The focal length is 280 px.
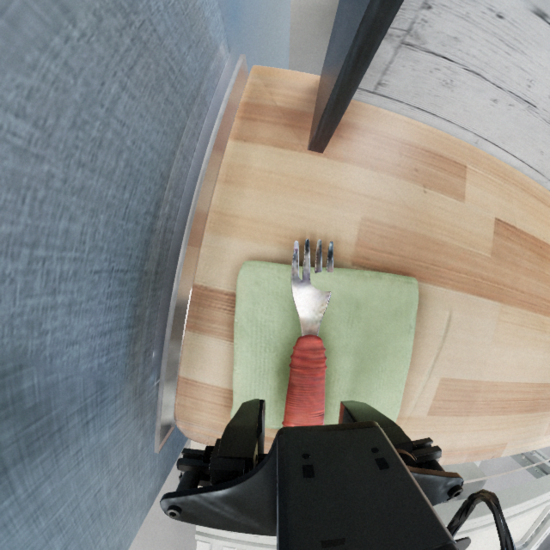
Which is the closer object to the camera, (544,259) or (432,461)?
(432,461)

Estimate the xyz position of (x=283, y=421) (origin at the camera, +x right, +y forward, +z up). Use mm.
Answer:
(5, 151, -86)

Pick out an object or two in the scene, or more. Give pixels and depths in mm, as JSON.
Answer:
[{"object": "fork", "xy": [309, 412], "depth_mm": 143}]

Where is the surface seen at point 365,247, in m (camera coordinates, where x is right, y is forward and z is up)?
(0.053, 0.160, 0.016)

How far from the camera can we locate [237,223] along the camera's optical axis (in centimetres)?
16.1

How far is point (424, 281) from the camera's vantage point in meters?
0.160

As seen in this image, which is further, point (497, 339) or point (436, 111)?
point (497, 339)

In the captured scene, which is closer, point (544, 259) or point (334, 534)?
point (334, 534)

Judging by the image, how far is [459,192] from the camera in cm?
15.8

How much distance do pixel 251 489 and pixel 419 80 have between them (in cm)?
19.5

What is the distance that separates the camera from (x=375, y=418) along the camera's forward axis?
4.02 inches

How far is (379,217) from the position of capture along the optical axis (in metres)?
0.159

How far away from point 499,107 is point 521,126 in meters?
0.023

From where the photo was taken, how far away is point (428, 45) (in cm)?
8.9

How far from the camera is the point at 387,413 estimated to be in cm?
15.4

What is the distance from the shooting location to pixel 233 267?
161 mm

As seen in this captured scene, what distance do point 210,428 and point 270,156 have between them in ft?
0.580

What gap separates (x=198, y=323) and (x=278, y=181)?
96 millimetres
